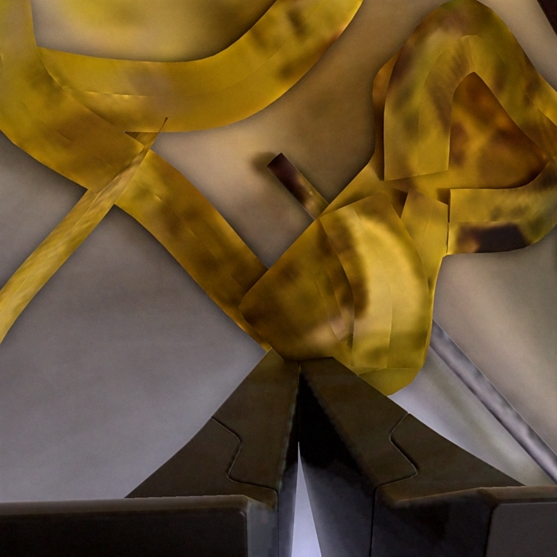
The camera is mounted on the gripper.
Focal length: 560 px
Question: How far are the crumpled yellow strip @ <495, 118> and the screwdriver @ <490, 399> from each other, in inches? Just the number.
Answer: 2.2

Question: Estimate depth: the surface at <223, 221>. Give it in inches. Just the number.
Answer: 4.1

Question: Depth estimate for the surface at <122, 547>, please. Give it in inches. Just the number.
Answer: 1.4

Question: What is the distance between the camera and the crumpled yellow strip @ <495, 118>, in inches? Just the number.
Answer: 4.4

Question: How far is the screwdriver @ <490, 399> from where the picture was taken, in inches? Just the number.
Answer: 4.6

Question: distance camera the surface at <212, 260>
Give it in inches. Just the number.
Answer: 4.2

Question: Find the distance between the surface at <223, 221> and the surface at <286, 546>. Give it in inches. Just the number.
Answer: 2.2

Question: Depth difference? the surface at <275, 406> vs. the surface at <479, 498>. Give it in inches. Just the number.
Answer: 1.6

